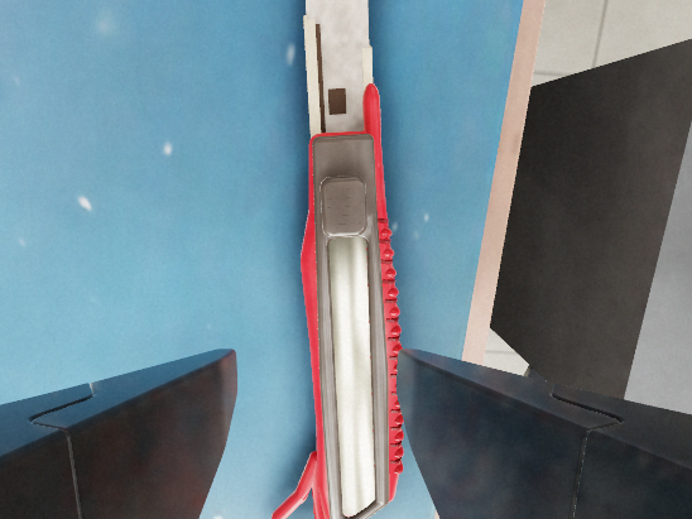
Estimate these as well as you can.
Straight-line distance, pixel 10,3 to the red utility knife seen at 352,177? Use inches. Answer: 4.3 in
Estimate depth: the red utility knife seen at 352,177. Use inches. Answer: 4.4 in
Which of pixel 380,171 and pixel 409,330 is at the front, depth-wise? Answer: Pixel 380,171
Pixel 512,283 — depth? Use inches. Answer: 9.5 in
